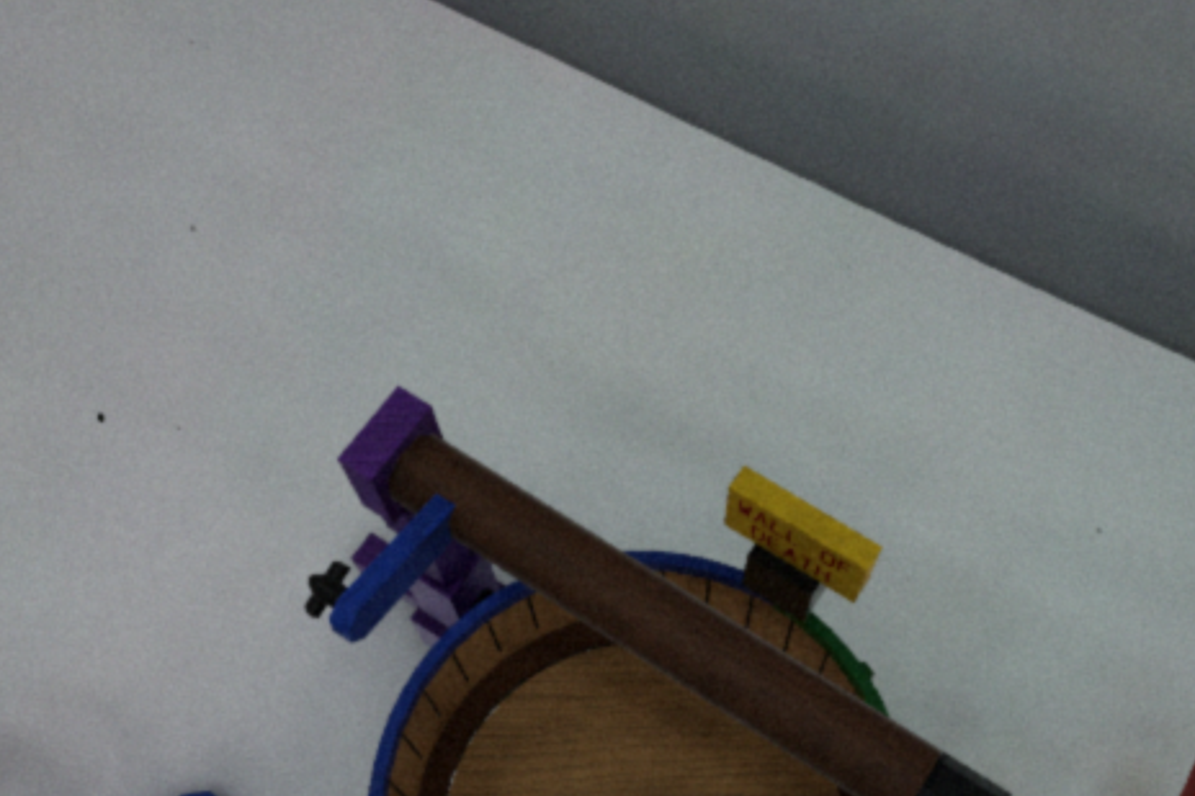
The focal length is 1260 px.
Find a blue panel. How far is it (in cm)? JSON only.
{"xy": [475, 632], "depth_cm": 47.5}
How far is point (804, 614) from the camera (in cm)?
45.9
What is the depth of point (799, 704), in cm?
37.7
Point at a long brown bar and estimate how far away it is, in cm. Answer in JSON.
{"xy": [606, 596], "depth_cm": 39.2}
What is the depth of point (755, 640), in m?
0.390
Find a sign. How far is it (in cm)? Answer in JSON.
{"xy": [817, 544], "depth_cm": 41.9}
